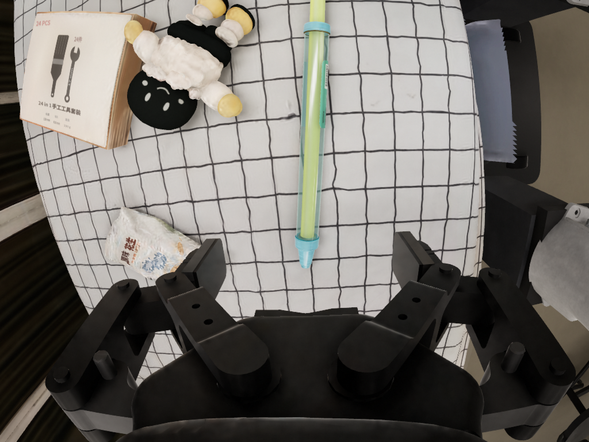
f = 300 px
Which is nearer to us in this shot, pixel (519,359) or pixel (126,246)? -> Pixel (519,359).
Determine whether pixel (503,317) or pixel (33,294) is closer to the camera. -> Going with pixel (503,317).
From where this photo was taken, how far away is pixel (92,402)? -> About 57 millimetres from the camera.
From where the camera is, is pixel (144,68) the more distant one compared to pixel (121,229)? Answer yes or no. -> No
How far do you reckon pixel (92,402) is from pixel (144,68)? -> Around 323 millimetres.
